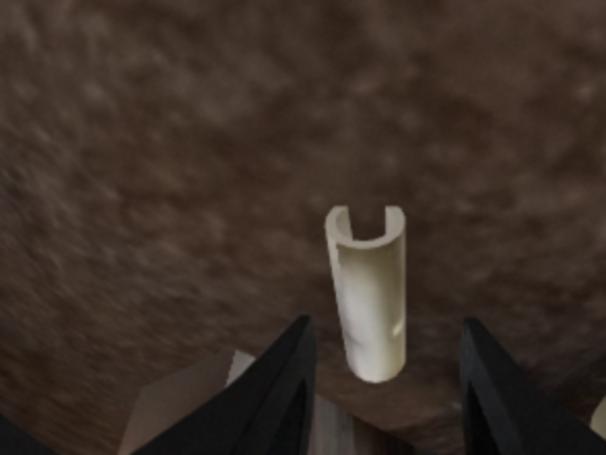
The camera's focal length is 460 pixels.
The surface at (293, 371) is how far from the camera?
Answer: Approx. 88 millimetres
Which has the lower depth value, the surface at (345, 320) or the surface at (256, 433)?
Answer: The surface at (256, 433)
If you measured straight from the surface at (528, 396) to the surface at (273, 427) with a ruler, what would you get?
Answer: Approx. 43 millimetres
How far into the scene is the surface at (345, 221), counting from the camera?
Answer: Approx. 103 millimetres
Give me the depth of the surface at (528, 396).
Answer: Approx. 63 millimetres
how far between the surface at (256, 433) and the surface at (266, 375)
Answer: Approx. 13 millimetres
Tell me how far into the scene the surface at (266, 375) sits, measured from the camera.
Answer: Approx. 78 millimetres
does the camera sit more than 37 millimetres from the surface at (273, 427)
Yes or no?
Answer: Yes
